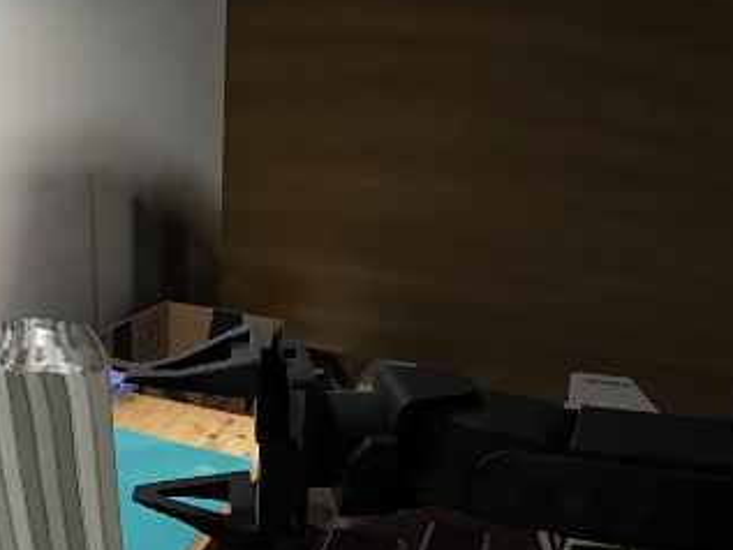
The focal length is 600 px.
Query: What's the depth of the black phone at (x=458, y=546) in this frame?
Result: Around 76.2 centimetres
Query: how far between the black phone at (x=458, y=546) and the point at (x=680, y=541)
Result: Around 55.0 centimetres
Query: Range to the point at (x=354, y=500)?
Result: Around 32.3 centimetres
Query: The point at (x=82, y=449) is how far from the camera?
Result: Around 24.4 centimetres
